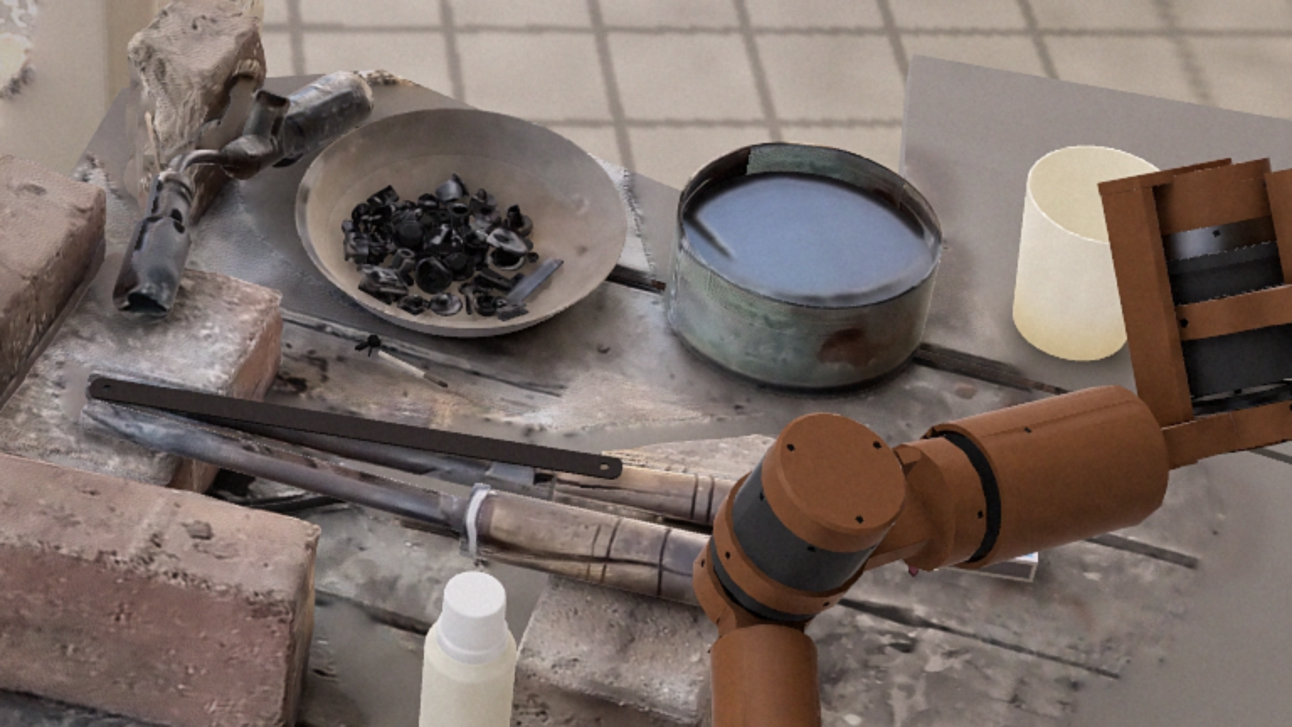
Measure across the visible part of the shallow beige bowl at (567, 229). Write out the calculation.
Physical size ≈ 20.6 cm
Edges: (296, 222), (627, 222)
Apparent size = 627 - 296 = 331 px
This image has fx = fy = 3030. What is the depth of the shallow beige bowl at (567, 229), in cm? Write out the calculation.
Depth = focal length · physical size / apparent size = 3030 · 20.6 / 331 = 188.6 cm
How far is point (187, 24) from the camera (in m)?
1.862
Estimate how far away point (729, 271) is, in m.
1.849
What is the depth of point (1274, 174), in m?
1.530
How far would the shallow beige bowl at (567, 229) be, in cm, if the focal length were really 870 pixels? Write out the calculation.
Depth = focal length · physical size / apparent size = 870 · 20.6 / 331 = 54.1 cm
